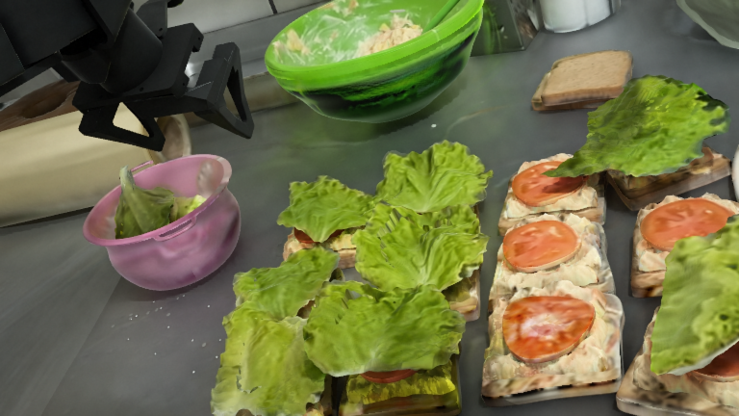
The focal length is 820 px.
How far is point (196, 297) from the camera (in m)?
0.792
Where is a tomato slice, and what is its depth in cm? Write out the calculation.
Position in the image: (524, 321)
Edge pixels: (502, 329), (590, 329)
Size in pixels = 590 - 502 = 88 px
Real size: about 6.0 cm
Depth = focal length * real size / size in pixels = 820 * 6.0 / 88 = 55.9 cm
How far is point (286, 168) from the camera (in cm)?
97.1
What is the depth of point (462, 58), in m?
0.926
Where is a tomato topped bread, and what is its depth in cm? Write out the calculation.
Position in the image: (576, 372)
Edge pixels: (484, 349), (622, 332)
Size in pixels = sqrt((622 - 484)^2 + (349 - 332)^2) = 139 px
Real size: about 9.3 cm
Depth = focal length * real size / size in pixels = 820 * 9.3 / 139 = 54.9 cm
